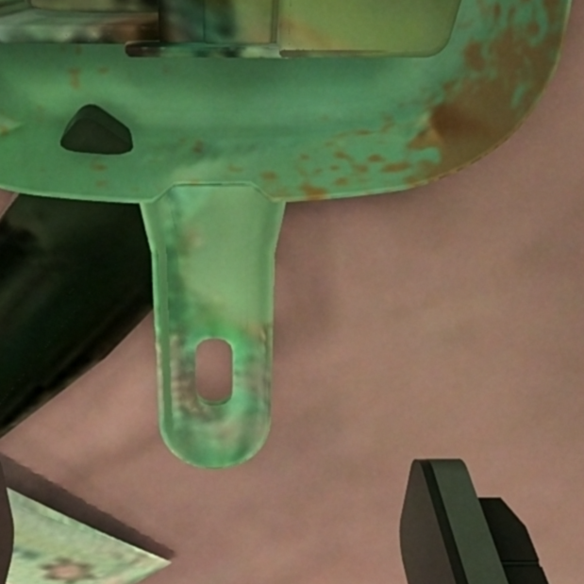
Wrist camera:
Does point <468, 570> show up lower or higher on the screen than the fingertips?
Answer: Lower
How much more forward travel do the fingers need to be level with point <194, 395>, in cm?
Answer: 7.2 cm
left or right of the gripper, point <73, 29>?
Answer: Left
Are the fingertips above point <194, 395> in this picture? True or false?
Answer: False
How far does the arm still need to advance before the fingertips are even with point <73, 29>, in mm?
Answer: 77 mm
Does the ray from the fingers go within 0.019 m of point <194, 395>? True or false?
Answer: False
